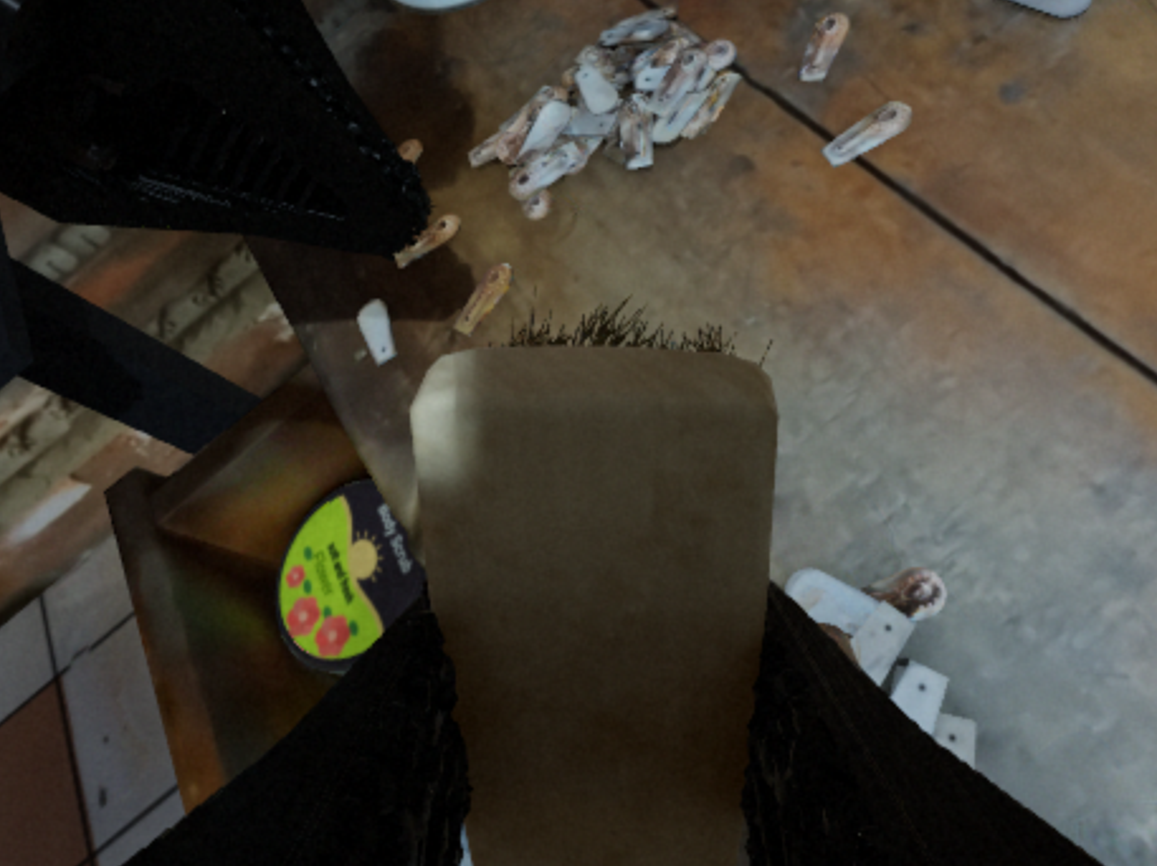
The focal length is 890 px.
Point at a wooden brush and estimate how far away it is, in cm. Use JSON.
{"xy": [613, 791], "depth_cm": 9.3}
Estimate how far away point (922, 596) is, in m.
0.205
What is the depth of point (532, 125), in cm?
31.7
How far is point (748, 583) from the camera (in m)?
0.078
